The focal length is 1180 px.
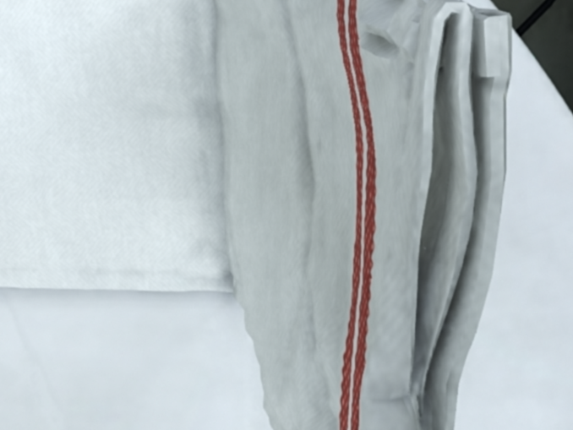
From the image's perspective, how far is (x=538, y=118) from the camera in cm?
46.7

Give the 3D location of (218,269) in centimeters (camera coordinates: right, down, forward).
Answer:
(-2.8, 2.3, 49.6)

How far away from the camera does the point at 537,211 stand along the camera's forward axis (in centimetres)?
47.4

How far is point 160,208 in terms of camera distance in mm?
489

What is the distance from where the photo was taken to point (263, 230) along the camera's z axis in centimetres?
35.8

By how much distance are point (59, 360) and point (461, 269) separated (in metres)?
0.391

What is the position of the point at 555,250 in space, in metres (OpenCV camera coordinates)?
(0.109, 0.014, 0.476)

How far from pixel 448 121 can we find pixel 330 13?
0.092 meters

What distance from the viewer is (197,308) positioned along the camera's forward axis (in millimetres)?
504

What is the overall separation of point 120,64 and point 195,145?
4.4cm

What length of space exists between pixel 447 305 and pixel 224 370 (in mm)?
366

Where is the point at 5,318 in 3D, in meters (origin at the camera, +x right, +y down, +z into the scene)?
(-0.122, 0.045, 0.519)

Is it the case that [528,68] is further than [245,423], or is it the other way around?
[245,423]

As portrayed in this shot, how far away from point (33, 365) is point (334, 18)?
330 mm

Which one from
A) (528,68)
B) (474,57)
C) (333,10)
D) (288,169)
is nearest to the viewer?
(474,57)

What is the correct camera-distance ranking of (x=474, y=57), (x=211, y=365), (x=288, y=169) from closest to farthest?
(x=474, y=57) < (x=288, y=169) < (x=211, y=365)

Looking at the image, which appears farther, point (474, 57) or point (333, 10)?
point (333, 10)

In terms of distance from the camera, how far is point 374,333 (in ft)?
0.499

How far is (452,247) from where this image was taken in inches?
5.87

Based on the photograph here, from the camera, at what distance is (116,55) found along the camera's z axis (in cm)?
47.7

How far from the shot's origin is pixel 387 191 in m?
0.171
